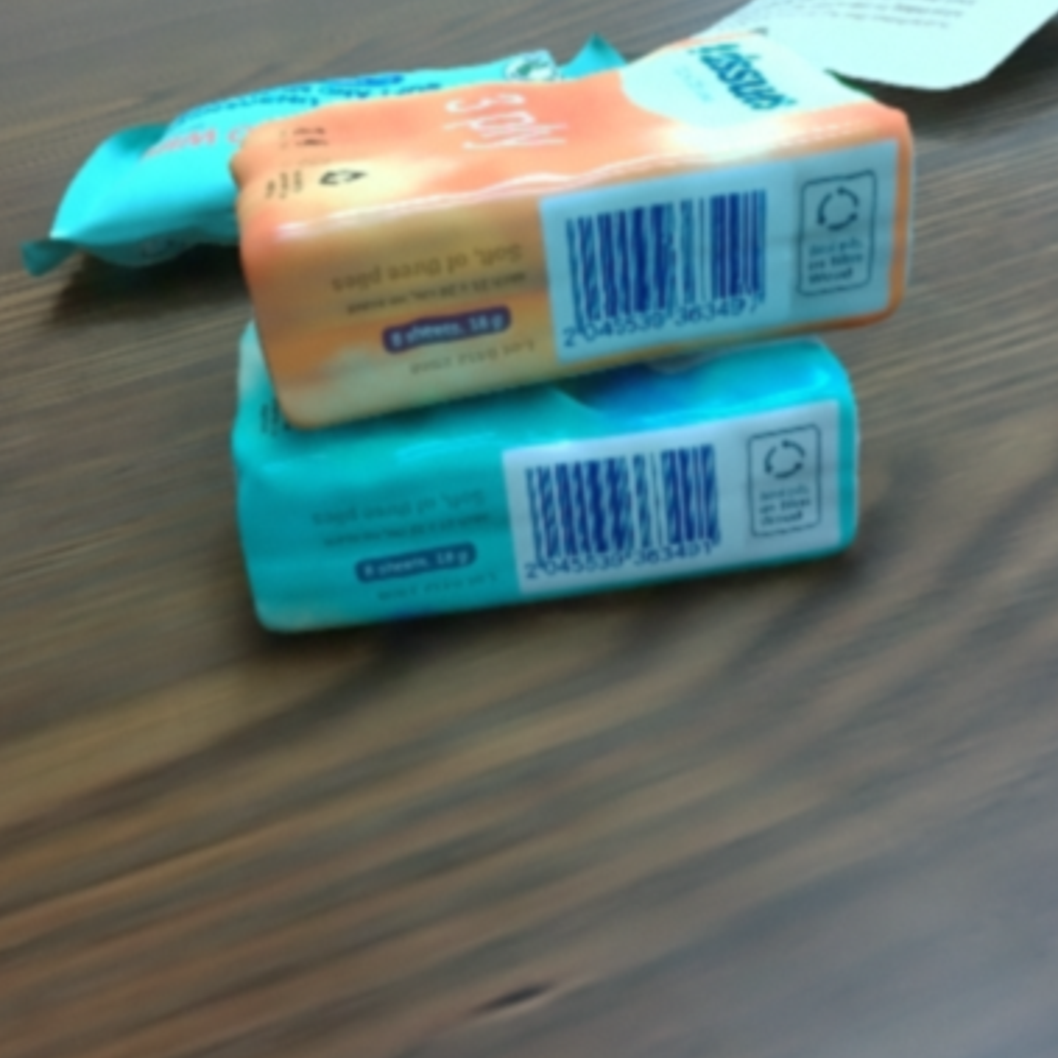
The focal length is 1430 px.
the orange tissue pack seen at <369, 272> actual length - 0.07 meters
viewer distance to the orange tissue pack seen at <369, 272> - 0.15 meters
